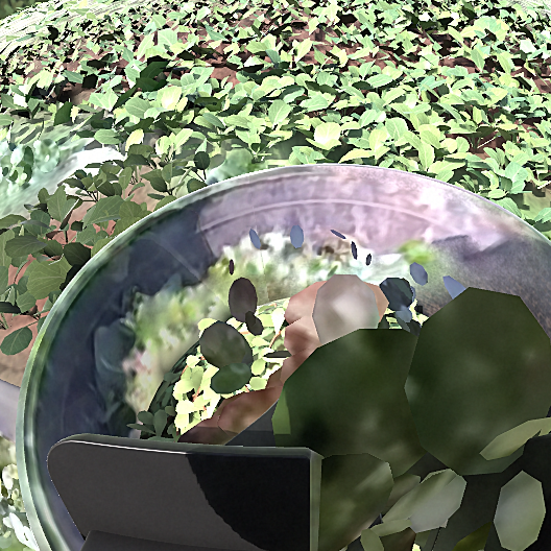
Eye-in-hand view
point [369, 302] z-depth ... 68 mm
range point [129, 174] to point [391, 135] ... 662 mm
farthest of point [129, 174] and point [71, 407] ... Point [129, 174]
